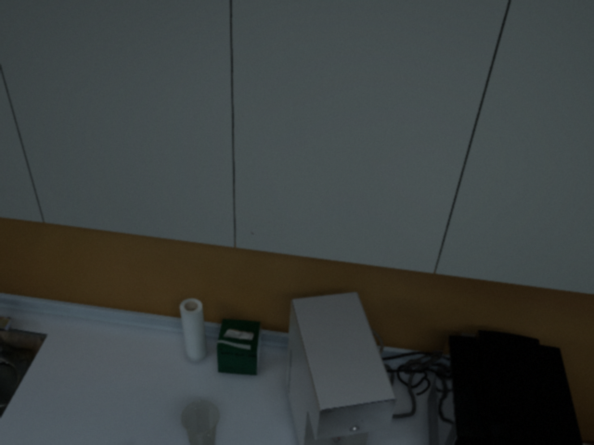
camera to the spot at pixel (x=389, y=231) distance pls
3.9 ft

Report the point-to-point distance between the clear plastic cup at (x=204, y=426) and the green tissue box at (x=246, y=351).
0.8 ft

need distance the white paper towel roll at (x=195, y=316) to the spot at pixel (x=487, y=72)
3.6 ft

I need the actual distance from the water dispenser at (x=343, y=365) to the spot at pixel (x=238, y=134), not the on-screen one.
2.0 ft

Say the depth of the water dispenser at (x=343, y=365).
4.7 ft

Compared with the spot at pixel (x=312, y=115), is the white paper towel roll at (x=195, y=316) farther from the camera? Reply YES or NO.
YES

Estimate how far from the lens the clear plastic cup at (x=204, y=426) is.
5.5 ft

